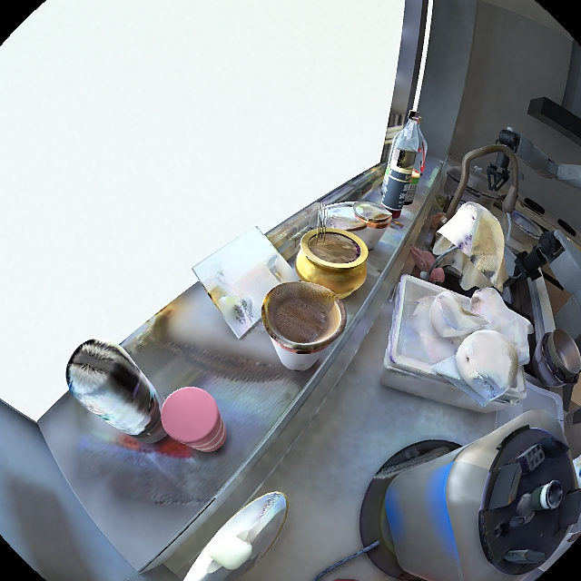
### Give me the depth of the cream hanging cloth at pixel (466, 231).
Estimated at 407 mm.

### Camera-to-pink cylindrical container at pixel (201, 428) range?
189 mm.

### Range to the spot at (114, 388)?
Roughly 154 mm from the viewpoint.

